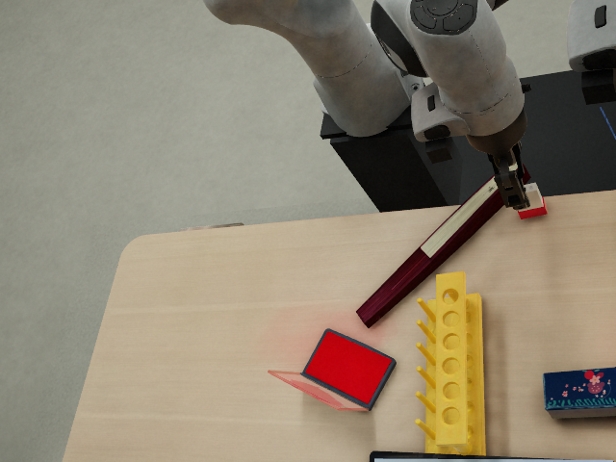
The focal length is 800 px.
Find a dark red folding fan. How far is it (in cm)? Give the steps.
Position in the image: (417, 261)
Endpoints: (422, 242), (442, 263)
Apparent size = sqrt((442 - 422)^2 + (263 - 242)^2) = 29 px
Physical size: about 4.2 cm
Distance = focal length * physical size / apparent size = 800 * 4.2 / 29 = 115.9 cm
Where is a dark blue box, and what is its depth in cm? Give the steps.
Position in the image: (582, 391)
Endpoints: (579, 370), (581, 417)
Apparent size = sqrt((581 - 579)^2 + (417 - 370)^2) = 47 px
Physical size: about 5.8 cm
Distance = focal length * physical size / apparent size = 800 * 5.8 / 47 = 98.7 cm
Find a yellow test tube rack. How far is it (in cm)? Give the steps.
Position in the image: (458, 352)
Endpoints: (446, 273), (450, 454)
Apparent size = sqrt((450 - 446)^2 + (454 - 273)^2) = 181 px
Physical size: about 23.0 cm
Distance = focal length * physical size / apparent size = 800 * 23.0 / 181 = 101.7 cm
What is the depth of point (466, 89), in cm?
85.0
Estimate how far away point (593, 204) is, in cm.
110.2
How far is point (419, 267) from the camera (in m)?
1.152
